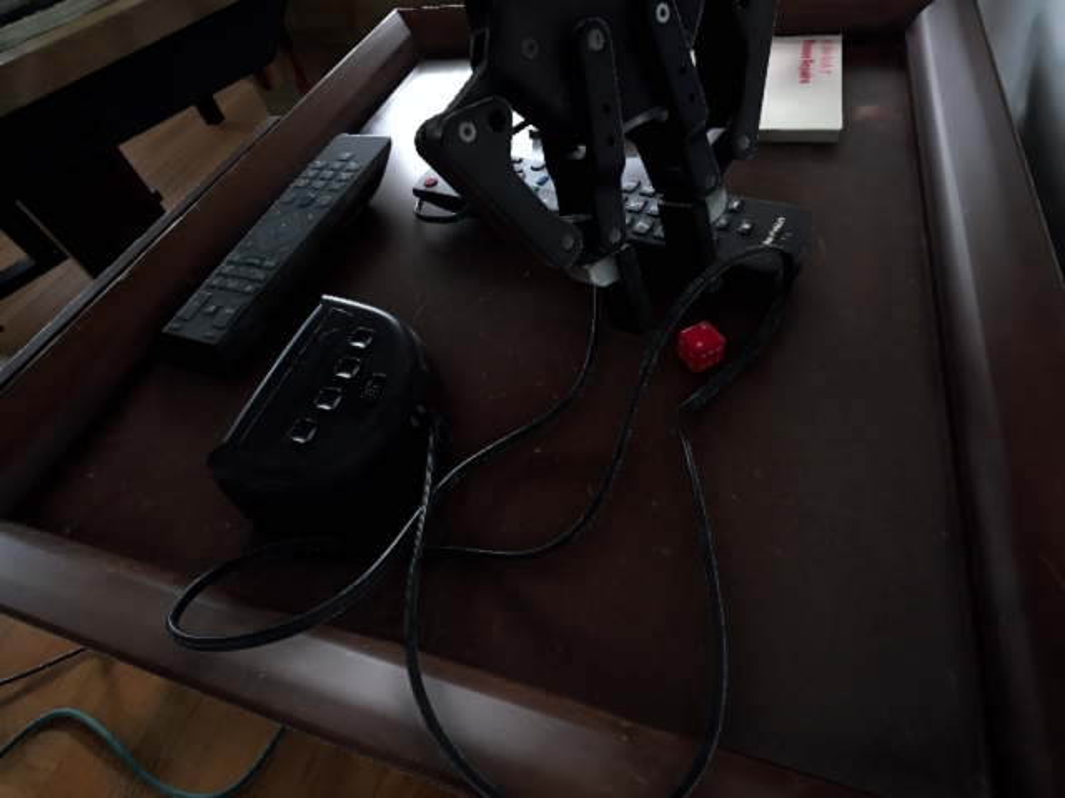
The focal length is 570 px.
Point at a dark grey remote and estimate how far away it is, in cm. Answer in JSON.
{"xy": [257, 266], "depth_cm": 30.6}
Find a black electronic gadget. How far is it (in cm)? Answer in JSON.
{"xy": [346, 364], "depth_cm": 22.3}
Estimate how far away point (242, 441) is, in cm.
20.3
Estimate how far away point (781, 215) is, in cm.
25.6
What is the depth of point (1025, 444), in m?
0.180
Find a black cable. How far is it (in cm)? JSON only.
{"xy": [180, 604], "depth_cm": 17.1}
